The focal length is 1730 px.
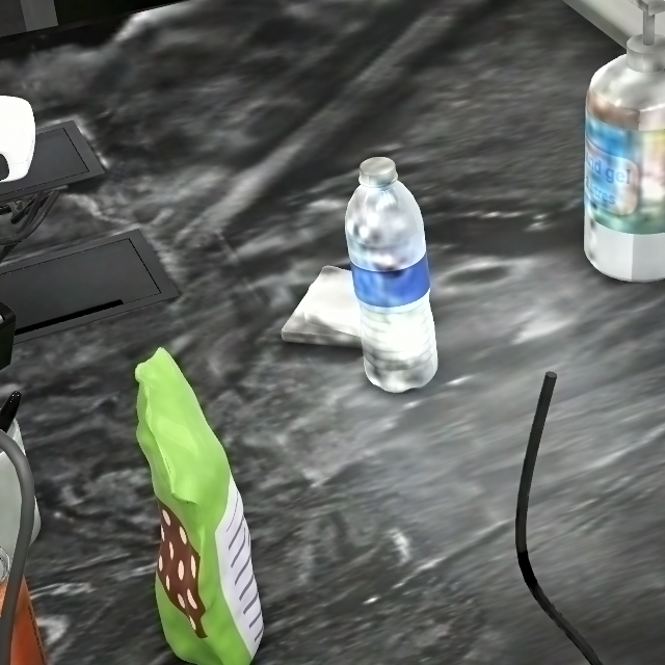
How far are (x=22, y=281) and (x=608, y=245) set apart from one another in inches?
21.71

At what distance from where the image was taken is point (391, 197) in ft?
4.47

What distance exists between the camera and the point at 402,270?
1.38 meters

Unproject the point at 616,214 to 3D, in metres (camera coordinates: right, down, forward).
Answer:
(0.248, -0.103, 1.513)

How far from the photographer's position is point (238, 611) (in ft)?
3.91

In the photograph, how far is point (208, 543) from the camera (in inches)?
44.38

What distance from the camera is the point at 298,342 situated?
1.52 m

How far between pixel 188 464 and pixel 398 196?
0.35 metres

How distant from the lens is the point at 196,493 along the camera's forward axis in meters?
1.10

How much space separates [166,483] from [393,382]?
0.38 m

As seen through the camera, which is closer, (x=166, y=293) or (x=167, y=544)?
(x=167, y=544)

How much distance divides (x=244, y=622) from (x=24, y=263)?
0.59m

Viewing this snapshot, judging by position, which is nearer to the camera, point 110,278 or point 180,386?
point 180,386

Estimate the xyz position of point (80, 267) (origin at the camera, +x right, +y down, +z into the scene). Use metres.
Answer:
(-0.241, -0.062, 1.659)

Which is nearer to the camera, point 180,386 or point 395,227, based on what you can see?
point 180,386

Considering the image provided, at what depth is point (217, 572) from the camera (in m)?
1.15

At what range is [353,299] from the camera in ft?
5.02

